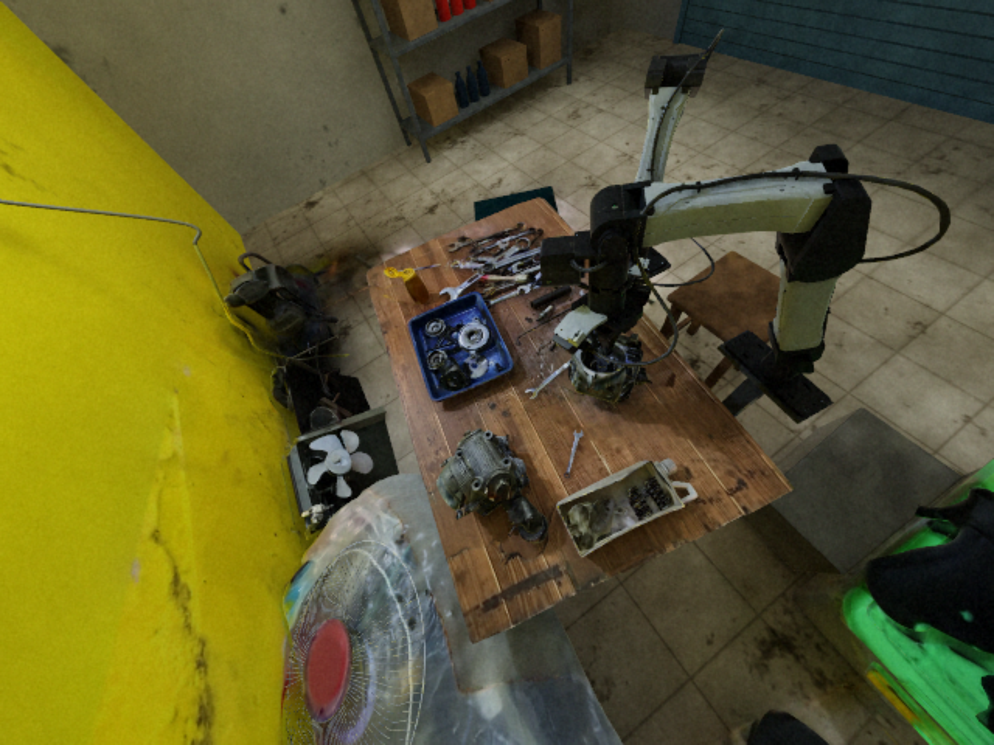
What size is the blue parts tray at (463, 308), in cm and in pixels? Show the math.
True size ≈ 21.8 cm
Edge pixels: (418, 363), (497, 329)
Size in the image = √((497 − 418)² + (363 − 329)²) = 86 px
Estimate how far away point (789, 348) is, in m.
0.569
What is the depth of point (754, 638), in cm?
105.2
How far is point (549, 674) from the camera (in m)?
0.673
